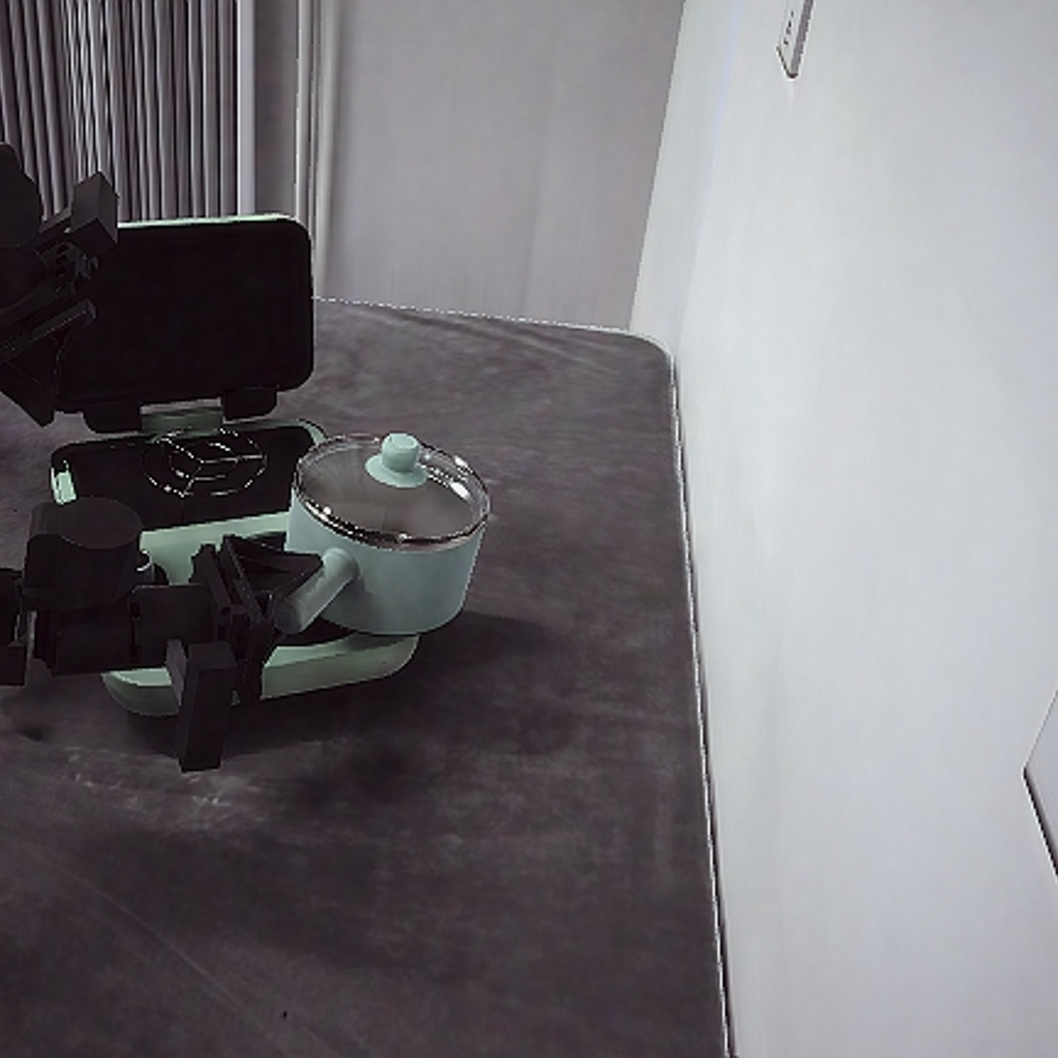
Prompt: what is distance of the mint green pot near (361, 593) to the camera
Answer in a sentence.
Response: The depth of the mint green pot near (361, 593) is 1123 mm.

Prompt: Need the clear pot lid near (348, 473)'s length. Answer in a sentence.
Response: The actual length of the clear pot lid near (348, 473) is close to 157 mm.

